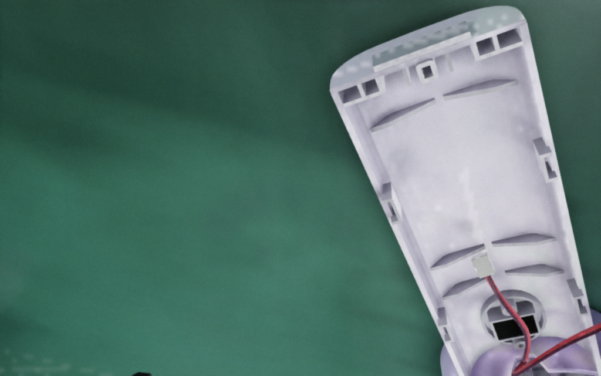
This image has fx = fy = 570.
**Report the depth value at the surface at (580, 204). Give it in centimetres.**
It's about 16.8cm away.

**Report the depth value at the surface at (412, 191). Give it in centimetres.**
It's about 14.8cm away.

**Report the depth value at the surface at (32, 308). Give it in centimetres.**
It's about 21.9cm away.

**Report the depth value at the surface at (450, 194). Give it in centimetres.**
It's about 14.9cm away.

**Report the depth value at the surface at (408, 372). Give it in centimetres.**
It's about 22.4cm away.

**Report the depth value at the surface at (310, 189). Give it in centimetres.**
It's about 17.3cm away.

